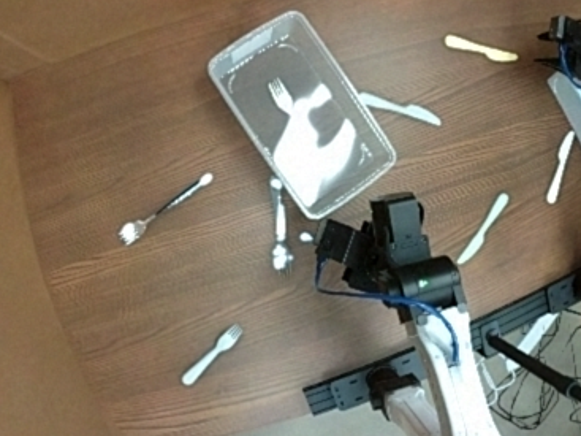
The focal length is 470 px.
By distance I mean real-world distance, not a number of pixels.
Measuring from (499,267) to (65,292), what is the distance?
86.7 centimetres

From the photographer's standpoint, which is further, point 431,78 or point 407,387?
point 431,78

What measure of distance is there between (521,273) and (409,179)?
1.086 feet

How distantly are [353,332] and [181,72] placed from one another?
582 mm

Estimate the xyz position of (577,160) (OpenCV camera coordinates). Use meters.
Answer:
(0.636, -0.121, 0.895)

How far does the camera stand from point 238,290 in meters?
0.851

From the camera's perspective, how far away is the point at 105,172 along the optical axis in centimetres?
81.0

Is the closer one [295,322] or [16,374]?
[16,374]

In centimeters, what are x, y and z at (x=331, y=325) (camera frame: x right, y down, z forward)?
(7.5, 20.6, 87.3)

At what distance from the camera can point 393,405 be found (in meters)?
0.681

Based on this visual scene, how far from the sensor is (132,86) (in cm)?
80.0

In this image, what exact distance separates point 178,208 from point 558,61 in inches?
28.86

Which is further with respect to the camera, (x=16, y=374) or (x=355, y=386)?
(x=355, y=386)

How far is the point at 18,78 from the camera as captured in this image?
77.6 cm

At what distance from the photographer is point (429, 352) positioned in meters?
0.461

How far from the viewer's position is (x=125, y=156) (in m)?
0.811

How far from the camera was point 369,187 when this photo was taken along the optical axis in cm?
85.6
